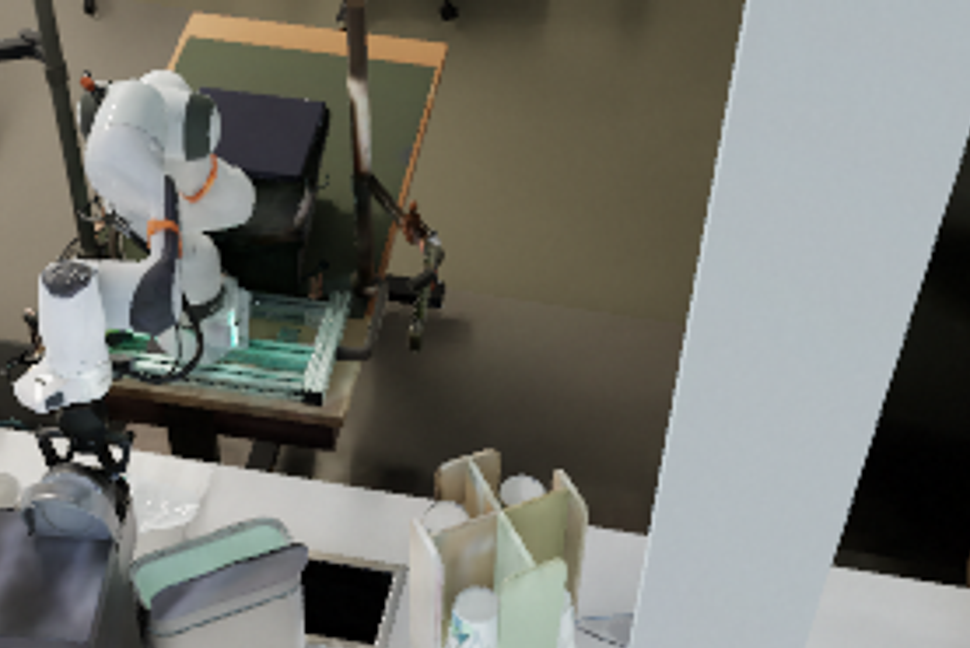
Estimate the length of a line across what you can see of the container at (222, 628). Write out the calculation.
Physical size ≈ 24.8 cm
Edges: (140, 633), (300, 579)
Apparent size = √((300 - 140)² + (633 - 579)²) = 169 px
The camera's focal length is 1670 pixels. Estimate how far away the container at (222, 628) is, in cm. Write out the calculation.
Distance from the camera = focal length × physical size / apparent size = 1670 × 24.8 / 169 = 245.1 cm
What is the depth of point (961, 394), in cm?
348.9
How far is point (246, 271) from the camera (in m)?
3.247
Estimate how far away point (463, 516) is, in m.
2.277
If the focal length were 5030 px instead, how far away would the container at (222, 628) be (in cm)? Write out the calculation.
Distance from the camera = focal length × physical size / apparent size = 5030 × 24.8 / 169 = 738.1 cm
